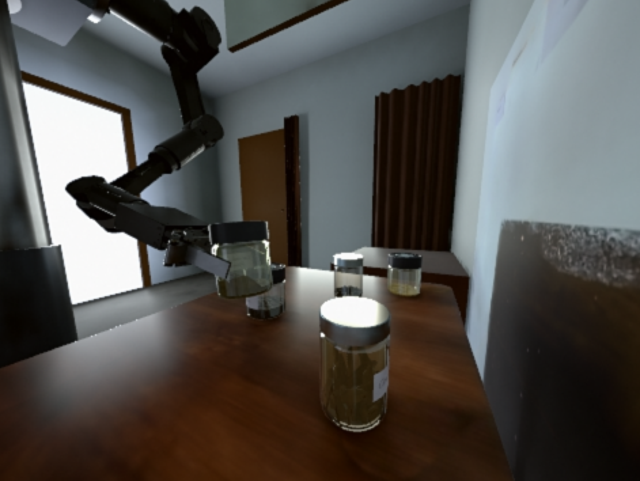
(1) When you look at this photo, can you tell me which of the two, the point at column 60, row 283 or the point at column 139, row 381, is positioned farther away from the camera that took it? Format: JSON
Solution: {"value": "point at column 60, row 283"}
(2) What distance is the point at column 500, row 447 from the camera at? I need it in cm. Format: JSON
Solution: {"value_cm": 18.5}
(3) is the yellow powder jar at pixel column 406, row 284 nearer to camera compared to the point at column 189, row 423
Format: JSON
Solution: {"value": false}
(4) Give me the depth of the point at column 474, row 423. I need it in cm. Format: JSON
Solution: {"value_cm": 20.9}
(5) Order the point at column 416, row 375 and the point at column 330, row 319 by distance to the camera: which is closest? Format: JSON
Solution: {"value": "point at column 330, row 319"}
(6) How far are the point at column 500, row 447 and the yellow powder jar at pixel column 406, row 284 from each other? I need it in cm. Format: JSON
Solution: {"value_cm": 37.3}
